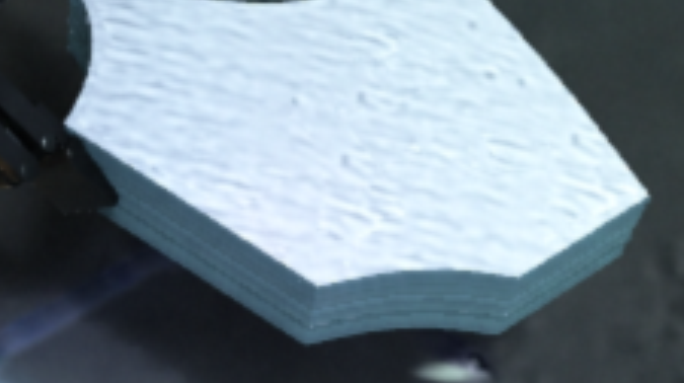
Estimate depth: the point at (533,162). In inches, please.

17.0 inches

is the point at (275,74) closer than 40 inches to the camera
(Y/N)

Y

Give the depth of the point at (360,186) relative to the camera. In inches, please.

16.6 inches

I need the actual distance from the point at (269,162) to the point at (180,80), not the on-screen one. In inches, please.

1.2 inches

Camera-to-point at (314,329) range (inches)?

16.7 inches

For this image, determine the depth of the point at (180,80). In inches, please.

17.0 inches

